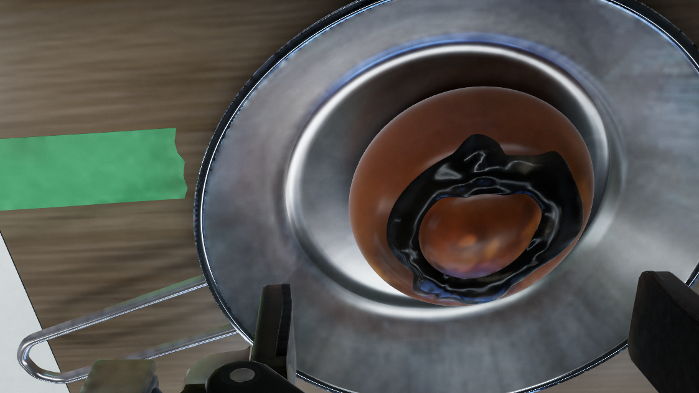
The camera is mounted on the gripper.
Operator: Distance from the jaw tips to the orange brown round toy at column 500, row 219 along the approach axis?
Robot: 7 mm
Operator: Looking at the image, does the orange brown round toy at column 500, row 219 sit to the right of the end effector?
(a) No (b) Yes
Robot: (b) Yes
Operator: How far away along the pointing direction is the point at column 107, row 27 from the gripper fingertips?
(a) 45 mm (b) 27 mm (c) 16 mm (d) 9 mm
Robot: (b) 27 mm
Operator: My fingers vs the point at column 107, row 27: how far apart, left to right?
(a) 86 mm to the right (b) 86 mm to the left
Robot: (b) 86 mm to the left
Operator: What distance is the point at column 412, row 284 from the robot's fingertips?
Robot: 20 mm
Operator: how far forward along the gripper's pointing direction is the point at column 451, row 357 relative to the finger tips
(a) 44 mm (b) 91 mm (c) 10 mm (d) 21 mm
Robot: (a) 44 mm
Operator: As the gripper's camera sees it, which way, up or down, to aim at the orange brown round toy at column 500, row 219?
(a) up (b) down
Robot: (a) up
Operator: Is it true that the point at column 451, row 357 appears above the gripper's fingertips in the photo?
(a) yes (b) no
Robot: (b) no
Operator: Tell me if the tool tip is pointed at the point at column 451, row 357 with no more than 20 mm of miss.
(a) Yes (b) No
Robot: (b) No
